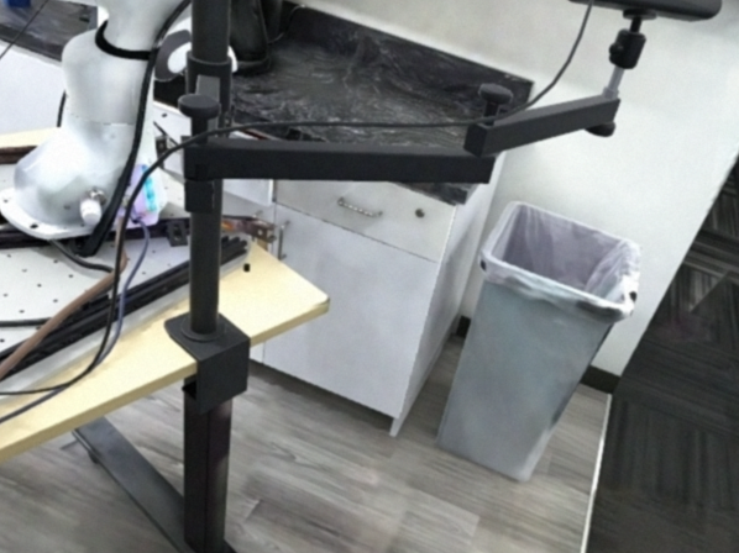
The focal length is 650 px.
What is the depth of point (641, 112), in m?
1.815
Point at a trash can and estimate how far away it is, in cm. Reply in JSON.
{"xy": [536, 362], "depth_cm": 167.2}
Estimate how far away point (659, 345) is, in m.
2.677
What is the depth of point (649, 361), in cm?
257.2
